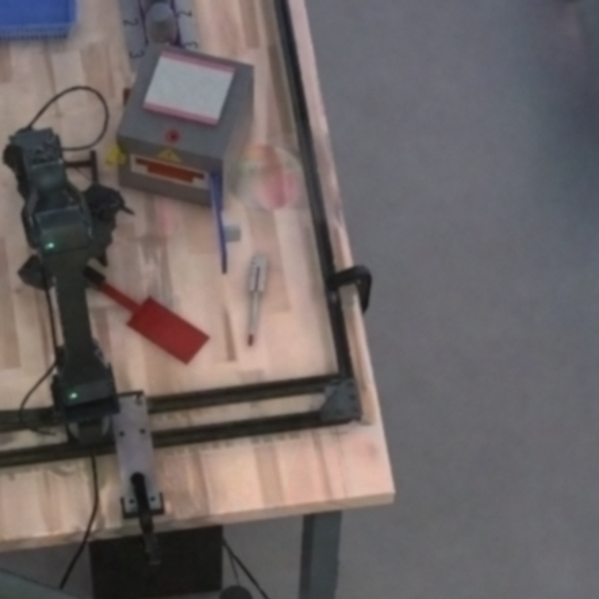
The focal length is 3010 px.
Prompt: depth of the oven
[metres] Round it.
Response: 4.3 metres.

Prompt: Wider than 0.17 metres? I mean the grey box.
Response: No.

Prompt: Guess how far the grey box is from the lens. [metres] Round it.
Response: 4.3 metres.

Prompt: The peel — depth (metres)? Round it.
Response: 4.4 metres.

